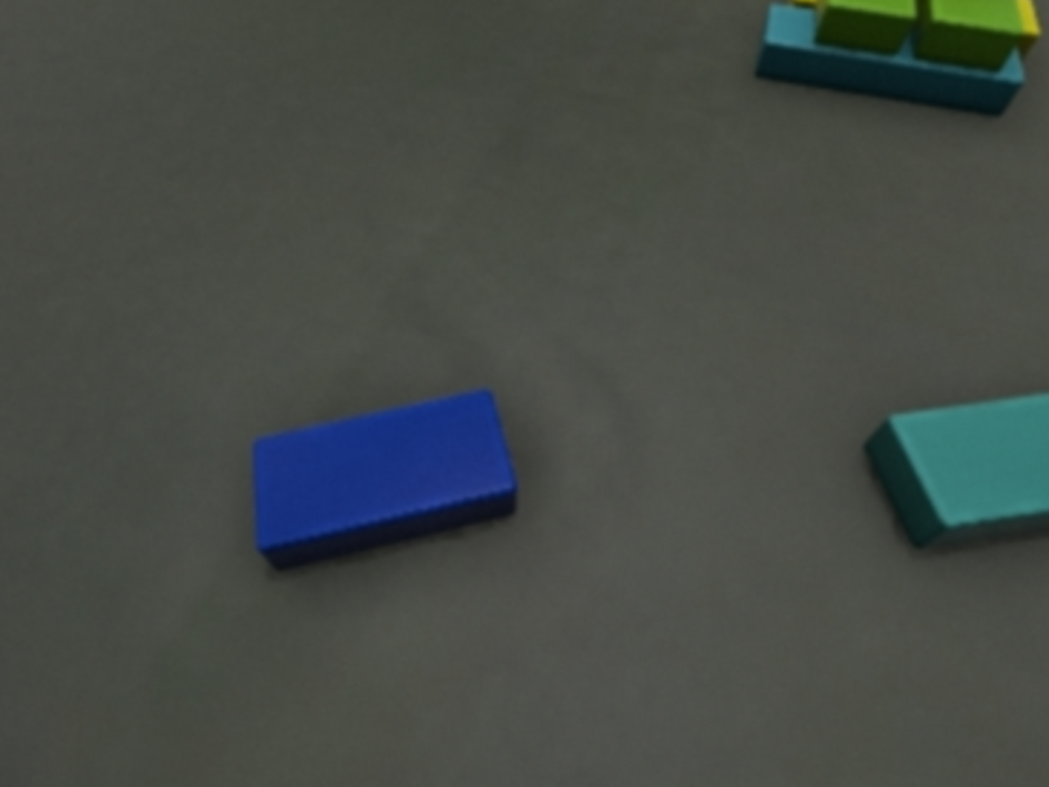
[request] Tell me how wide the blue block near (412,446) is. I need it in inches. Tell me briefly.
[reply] 1 inch, roughly.
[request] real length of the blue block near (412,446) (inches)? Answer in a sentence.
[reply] My estimate is 2 inches.
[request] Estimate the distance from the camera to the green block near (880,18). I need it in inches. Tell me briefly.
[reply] Somewhere near 9 inches.
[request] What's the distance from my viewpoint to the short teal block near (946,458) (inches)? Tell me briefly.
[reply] 6 inches from the camera.
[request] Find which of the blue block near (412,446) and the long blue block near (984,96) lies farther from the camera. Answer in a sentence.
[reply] The long blue block is more distant.
